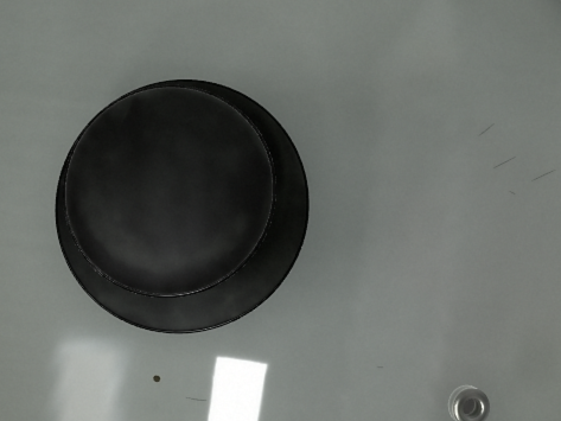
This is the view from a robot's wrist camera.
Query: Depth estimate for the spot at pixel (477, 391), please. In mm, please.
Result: 212
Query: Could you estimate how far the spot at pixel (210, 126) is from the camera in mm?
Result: 191
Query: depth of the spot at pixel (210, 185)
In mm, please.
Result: 188
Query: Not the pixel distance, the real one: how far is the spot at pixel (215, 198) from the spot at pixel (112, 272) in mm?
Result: 27
